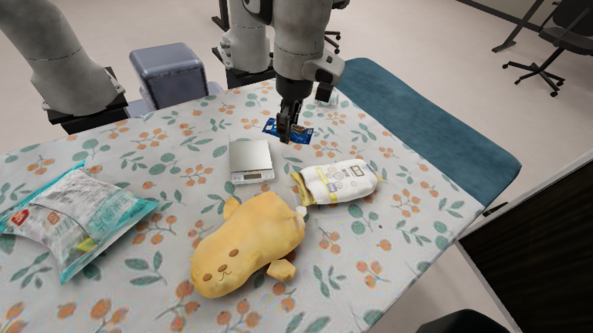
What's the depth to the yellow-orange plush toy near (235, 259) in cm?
37.9 cm
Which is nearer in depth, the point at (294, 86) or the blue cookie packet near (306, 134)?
the point at (294, 86)
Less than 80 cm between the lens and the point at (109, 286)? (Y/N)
Y
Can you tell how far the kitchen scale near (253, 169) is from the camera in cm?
55.4 cm
